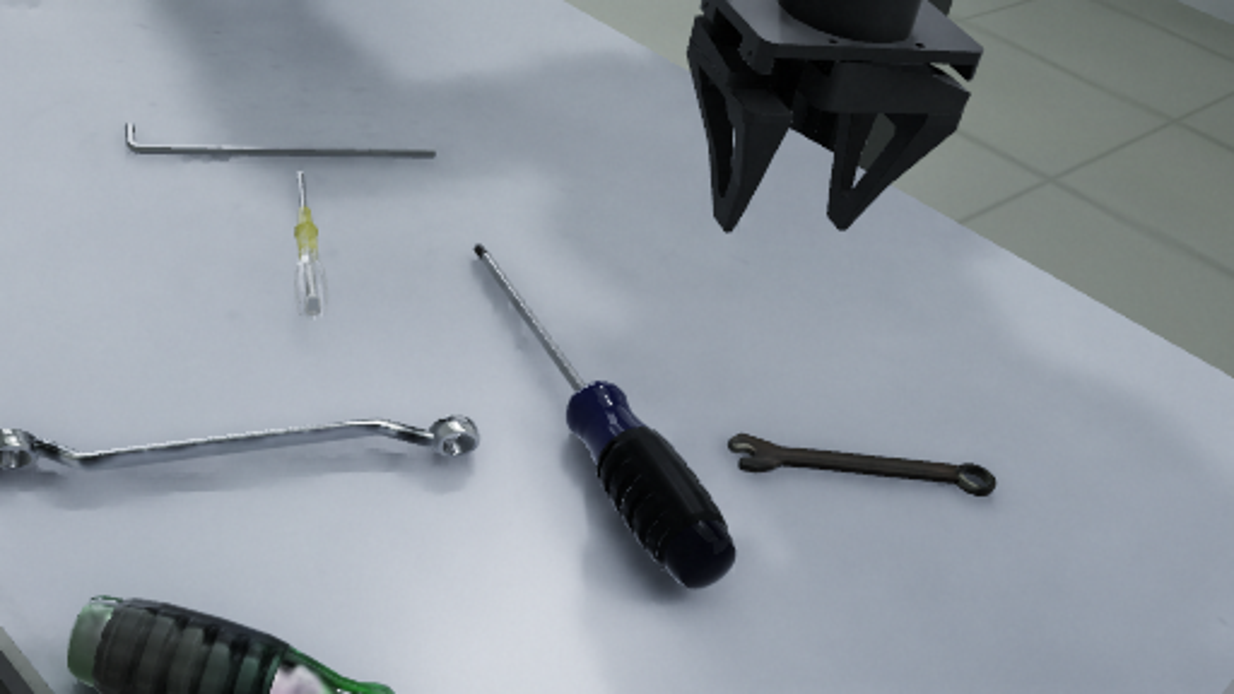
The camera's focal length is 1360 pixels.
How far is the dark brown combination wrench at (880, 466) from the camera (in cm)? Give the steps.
Actual span ≈ 12.8 cm
Endpoints: (730, 451), (995, 478)
Span in pixels = sqrt((995 - 730)^2 + (478 - 451)^2) = 266 px
Depth = focal length * actual span / span in pixels = 1360 * 12.8 / 266 = 65.4 cm
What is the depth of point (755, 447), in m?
0.63
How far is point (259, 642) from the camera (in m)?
0.44
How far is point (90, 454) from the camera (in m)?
0.53
